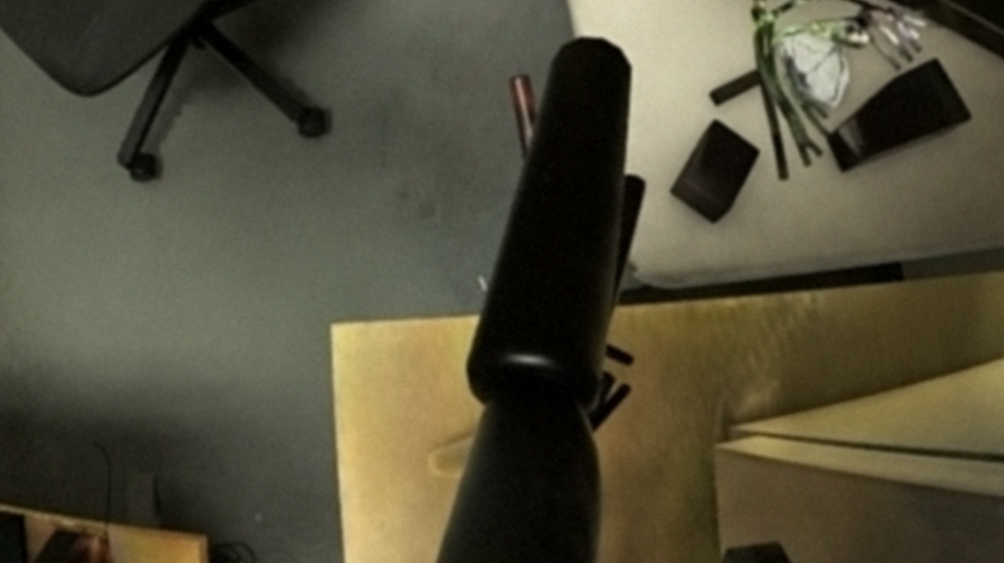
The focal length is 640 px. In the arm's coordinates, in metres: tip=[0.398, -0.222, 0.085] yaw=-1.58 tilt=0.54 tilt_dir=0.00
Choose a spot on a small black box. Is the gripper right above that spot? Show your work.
Small black box: at (729, 152)
Where the gripper would land: (437, 466)
Error right in the image: about 0.210 m
Error up in the image: about 0.191 m
Image right, in the arm's axes = (cos(yaw), sin(yaw)) = (cos(-1.58), sin(-1.58)) = (-0.009, -1.000)
Image up, in the arm's axes = (-sin(yaw), cos(yaw)) = (1.000, -0.009)
Move = error right * image right + error up * image up = 0.210 * (-0.009, -1.000) + 0.191 * (1.000, -0.009) = (0.189, -0.212) m
Target = tip + move = (0.398, -0.222) + (0.189, -0.212) = (0.587, -0.434) m
Length of the move = sqrt(0.189^2 + (-0.212)^2) = 0.284 m
Lined up (within 0.02 m)? 0.284 >= 0.02, so no
